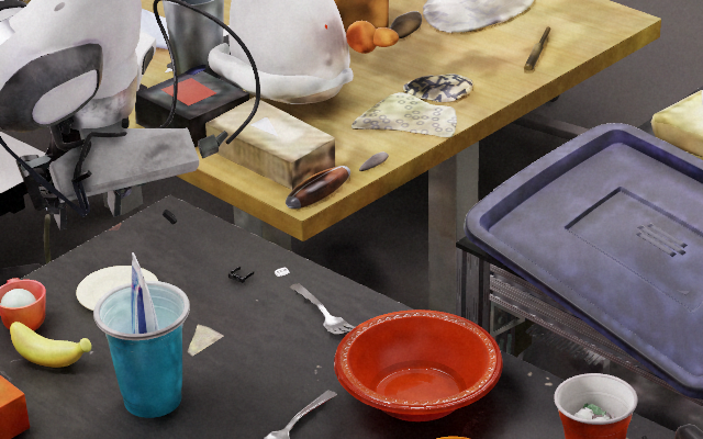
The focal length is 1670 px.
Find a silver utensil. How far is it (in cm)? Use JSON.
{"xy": [330, 322], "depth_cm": 190.2}
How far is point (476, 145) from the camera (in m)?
2.698
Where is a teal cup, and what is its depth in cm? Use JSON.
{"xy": [147, 368], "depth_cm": 172.4}
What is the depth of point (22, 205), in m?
2.459
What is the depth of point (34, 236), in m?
3.481
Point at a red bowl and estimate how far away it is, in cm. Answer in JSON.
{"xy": [389, 378], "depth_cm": 181.1}
